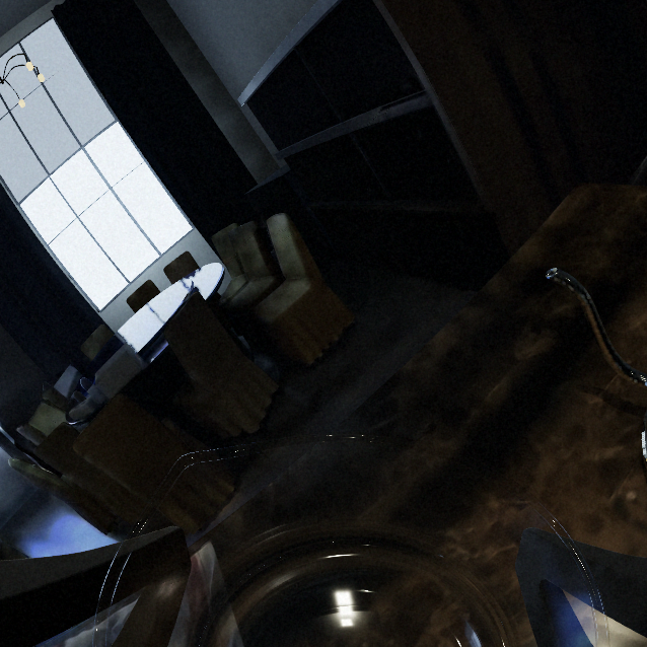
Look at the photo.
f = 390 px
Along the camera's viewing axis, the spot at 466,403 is 40.9 centimetres out.
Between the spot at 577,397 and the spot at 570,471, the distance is 8.1 centimetres.
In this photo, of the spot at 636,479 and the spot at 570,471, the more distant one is the spot at 570,471.
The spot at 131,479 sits 168.0 centimetres from the camera.
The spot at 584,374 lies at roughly 33.4 centimetres from the camera.
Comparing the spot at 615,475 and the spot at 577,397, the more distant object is the spot at 577,397.
